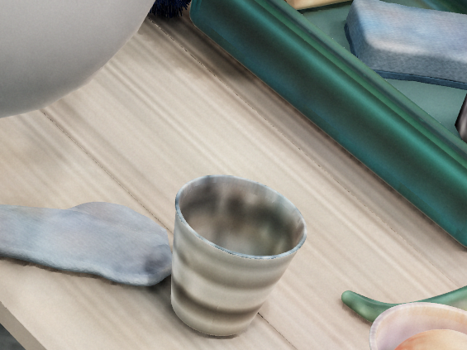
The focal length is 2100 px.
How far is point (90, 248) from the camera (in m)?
1.26
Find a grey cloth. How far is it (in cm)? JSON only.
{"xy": [40, 236], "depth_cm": 125.8}
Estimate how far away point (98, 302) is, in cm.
124.2
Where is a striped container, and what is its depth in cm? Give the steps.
Position in the image: (228, 244)
Edge pixels: (234, 334), (243, 178)
Size in pixels = sqrt((243 - 234)**2 + (334 - 178)**2) = 156 px
Actual size ~ 9.3 cm
Distance from the camera = focal length * actual size / size in pixels = 2100 * 9.3 / 156 = 125.2 cm
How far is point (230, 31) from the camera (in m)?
1.49
